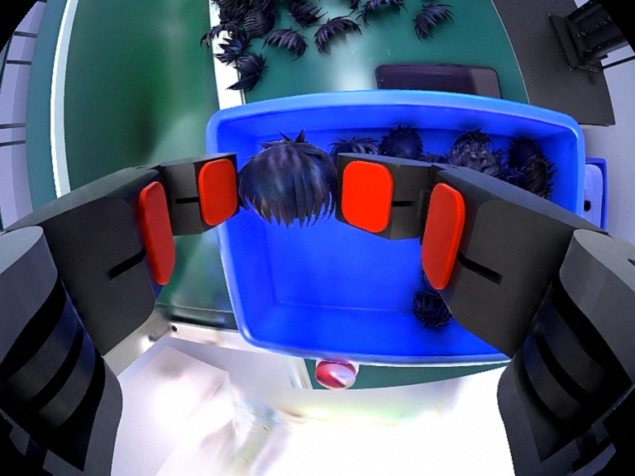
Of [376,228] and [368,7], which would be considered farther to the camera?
[368,7]

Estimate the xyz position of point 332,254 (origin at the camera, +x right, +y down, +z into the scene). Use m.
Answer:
(0.020, 0.023, 0.335)

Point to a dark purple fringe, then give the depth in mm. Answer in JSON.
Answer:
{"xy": [338, 23], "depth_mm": 230}

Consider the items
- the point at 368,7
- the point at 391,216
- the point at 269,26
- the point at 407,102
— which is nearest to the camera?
the point at 391,216

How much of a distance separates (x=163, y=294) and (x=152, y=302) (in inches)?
20.74

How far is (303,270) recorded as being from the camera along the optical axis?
351mm

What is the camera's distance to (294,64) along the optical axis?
0.913 feet

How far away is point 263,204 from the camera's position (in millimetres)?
134

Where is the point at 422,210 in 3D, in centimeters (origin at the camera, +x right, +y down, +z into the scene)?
(5.2, -1.4, 11.8)

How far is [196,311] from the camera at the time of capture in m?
0.52

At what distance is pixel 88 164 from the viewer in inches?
17.82

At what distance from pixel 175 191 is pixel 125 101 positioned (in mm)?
520

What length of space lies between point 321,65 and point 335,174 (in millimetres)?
229

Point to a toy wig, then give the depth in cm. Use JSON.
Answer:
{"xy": [302, 168], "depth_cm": 12.6}

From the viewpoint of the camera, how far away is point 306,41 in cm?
26.6

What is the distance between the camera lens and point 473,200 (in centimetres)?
6.0

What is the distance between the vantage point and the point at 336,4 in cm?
24.1

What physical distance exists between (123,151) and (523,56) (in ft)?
3.29
